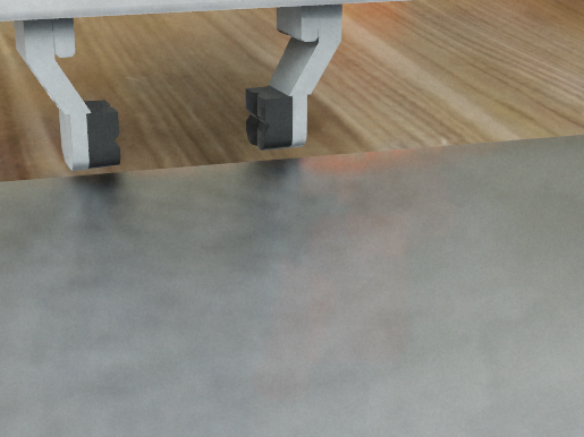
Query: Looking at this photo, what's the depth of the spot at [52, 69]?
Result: 11.0 in
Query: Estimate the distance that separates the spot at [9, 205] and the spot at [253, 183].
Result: 2.8 in
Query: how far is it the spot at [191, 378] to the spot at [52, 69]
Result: 4.4 in
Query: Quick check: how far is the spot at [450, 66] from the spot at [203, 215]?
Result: 8.7 in
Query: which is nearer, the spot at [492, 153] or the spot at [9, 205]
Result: the spot at [9, 205]
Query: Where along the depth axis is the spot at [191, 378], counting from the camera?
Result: 8.3 in
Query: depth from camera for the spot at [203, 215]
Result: 10.8 in
